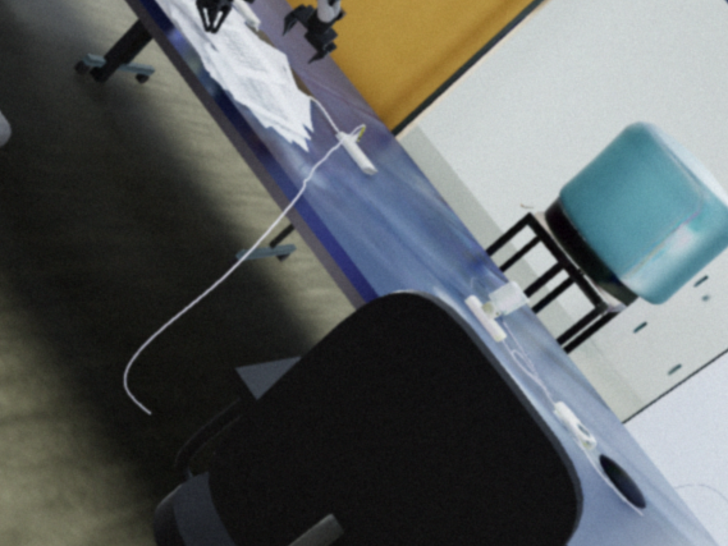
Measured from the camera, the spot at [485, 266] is 3.69 m away.
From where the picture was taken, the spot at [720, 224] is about 3.59 m away.
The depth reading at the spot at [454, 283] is 3.29 m.
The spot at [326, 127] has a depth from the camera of 3.37 m.
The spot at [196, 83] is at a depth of 2.95 m.
